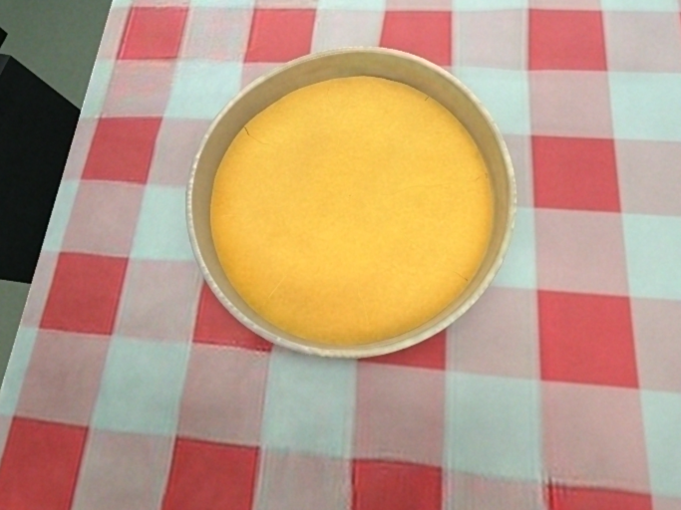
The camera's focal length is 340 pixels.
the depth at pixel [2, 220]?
9 in or so.
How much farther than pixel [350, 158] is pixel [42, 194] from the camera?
It's 5 in farther away.
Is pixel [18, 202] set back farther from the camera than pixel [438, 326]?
Yes.
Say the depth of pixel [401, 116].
Estimated at 5 in.
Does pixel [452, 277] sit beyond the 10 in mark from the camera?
No.
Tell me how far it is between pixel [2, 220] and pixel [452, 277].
They're about 12 in apart.
